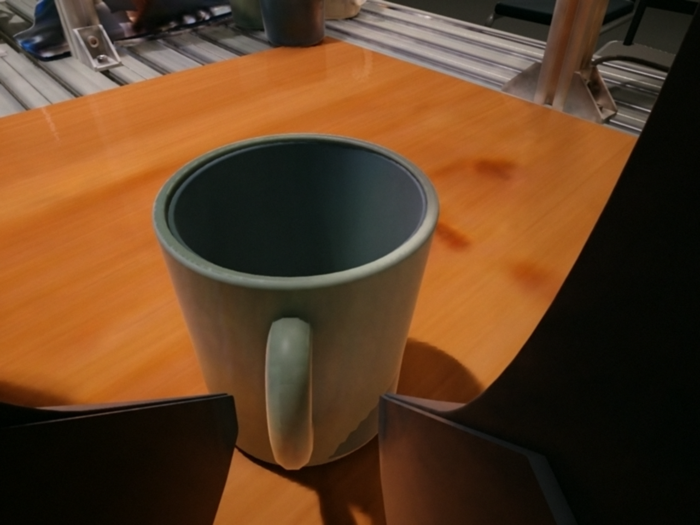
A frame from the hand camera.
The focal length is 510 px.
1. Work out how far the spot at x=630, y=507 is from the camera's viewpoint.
0.8 inches
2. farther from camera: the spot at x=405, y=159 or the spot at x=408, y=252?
the spot at x=405, y=159
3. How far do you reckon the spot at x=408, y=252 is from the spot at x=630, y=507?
4.2 inches
